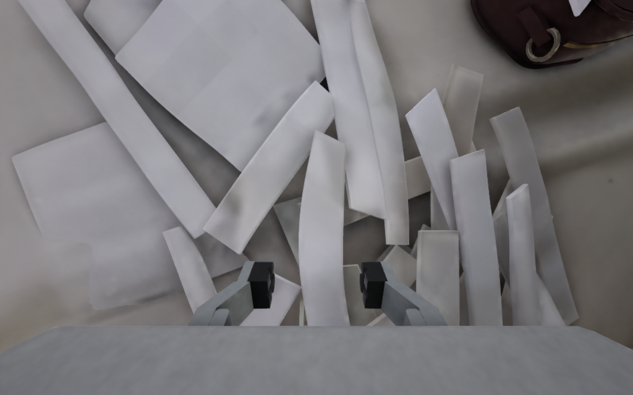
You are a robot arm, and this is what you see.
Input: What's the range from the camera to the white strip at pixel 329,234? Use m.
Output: 0.160 meters.
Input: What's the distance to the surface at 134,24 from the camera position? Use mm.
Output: 198 millimeters.
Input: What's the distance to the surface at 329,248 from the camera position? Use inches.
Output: 6.3 inches.
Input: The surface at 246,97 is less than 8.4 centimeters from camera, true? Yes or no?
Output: No.
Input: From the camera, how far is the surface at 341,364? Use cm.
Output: 7.1 centimeters.
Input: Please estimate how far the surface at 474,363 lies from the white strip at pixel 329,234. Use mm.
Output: 100 millimeters.
